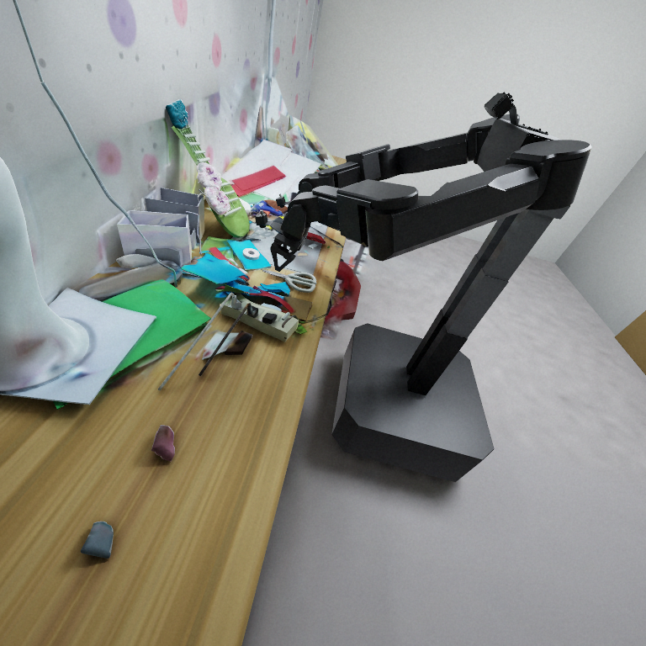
Tell me if the green ukulele shaped craft seen at column 220, row 206 is farther away than the green sheet seen at column 171, row 326.
Yes
Is the white board seen at column 109, row 335 nearer the camera than the red sheets seen at column 268, row 173 is?
Yes
Quick one: how much further out is the spot at column 468, row 420 than the grey cord seen at column 60, row 113?
29.4 inches
For the long grey-brown slab seen at column 132, row 283 and the spot at column 590, row 640, which is farther from the camera?
The spot at column 590, row 640
How far does the camera sit from the spot at column 237, row 628?
15.2 inches
Along the viewing direction, how far away is the spot at column 344, row 270?
83.1 inches
Can you see whether the spot at column 15, row 32 or the spot at column 452, row 480 is farther from the camera?
The spot at column 452, row 480
camera to the spot at column 187, row 80 distance pls
37.8 inches
